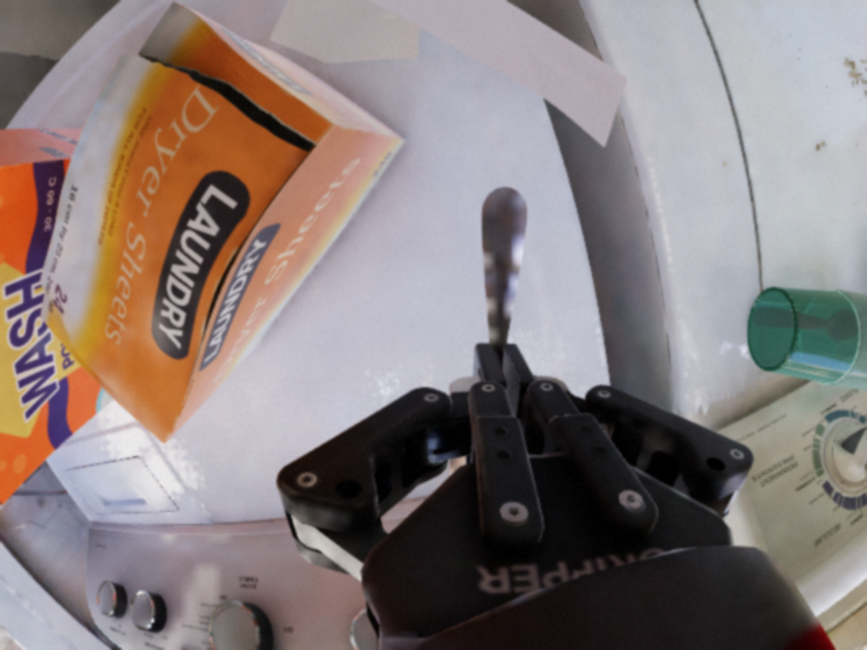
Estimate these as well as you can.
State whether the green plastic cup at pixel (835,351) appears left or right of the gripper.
right
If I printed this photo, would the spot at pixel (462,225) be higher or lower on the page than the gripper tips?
higher
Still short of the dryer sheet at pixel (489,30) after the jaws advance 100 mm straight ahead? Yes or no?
no
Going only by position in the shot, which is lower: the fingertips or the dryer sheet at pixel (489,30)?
the fingertips
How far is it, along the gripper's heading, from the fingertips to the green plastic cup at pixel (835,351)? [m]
approx. 0.011 m
